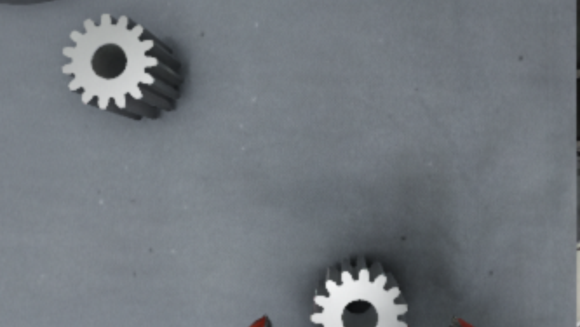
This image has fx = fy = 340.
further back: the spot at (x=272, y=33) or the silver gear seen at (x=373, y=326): The spot at (x=272, y=33).
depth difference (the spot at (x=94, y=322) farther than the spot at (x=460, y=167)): 2.5 centimetres.
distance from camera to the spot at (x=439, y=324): 15.3 centimetres.
